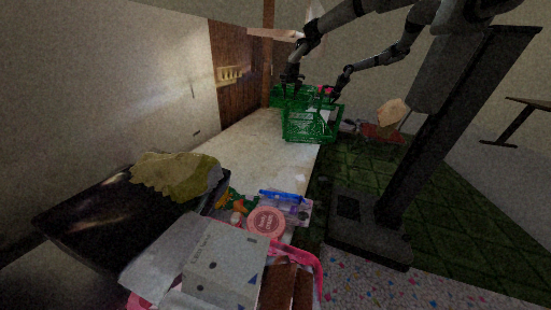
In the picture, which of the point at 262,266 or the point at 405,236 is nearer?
the point at 262,266

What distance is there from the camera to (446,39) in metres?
0.611

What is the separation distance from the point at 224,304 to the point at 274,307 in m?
0.072

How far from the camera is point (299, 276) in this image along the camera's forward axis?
26.4 centimetres

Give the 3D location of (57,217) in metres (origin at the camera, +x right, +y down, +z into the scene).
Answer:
(-0.397, 0.115, 0.309)

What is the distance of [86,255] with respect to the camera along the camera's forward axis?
10.49 inches

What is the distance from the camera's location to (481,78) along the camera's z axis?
0.628 metres

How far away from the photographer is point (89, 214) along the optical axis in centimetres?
31.9

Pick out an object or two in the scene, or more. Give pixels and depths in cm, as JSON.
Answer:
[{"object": "green plastic basket", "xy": [327, 139], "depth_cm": 83.9}, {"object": "yellow green snack bag", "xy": [175, 169], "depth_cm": 35.1}, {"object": "red chair", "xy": [366, 132], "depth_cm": 171.9}, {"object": "white carton", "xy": [229, 281], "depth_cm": 23.7}]

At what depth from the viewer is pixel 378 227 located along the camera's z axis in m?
1.075

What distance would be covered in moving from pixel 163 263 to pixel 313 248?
1.058 meters

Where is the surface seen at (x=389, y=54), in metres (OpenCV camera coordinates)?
(0.683, -0.605, 1.020)

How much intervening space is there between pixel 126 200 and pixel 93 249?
10.0cm

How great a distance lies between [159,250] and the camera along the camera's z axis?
0.920 ft

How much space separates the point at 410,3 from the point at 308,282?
27.96 inches

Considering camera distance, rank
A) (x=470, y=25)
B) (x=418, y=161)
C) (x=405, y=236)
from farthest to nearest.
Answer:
(x=405, y=236)
(x=418, y=161)
(x=470, y=25)

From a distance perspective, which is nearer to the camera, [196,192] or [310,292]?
[310,292]

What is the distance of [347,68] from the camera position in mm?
1107
